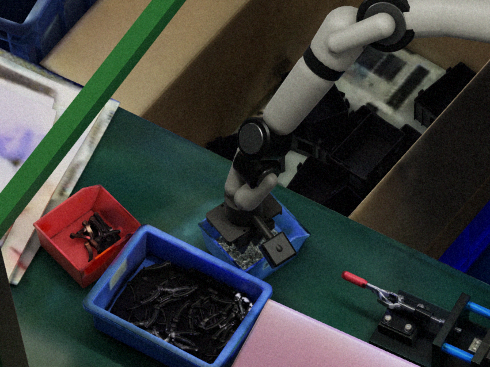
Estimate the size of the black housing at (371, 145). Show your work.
Real size ≈ 13.9 cm
Opposite edges: (338, 182), (391, 124)
Size in the image = √((391 - 338)² + (182 - 124)²) = 79 px
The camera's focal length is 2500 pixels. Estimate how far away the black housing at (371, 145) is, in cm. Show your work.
Distance from the camera = focal length · real size / size in the image = 2500 · 13.9 / 79 = 439.9 cm
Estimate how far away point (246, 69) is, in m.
4.48
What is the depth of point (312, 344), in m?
3.69
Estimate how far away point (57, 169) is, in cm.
401.3
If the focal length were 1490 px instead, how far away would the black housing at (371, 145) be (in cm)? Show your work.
Distance from the camera = focal length · real size / size in the image = 1490 · 13.9 / 79 = 262.2 cm
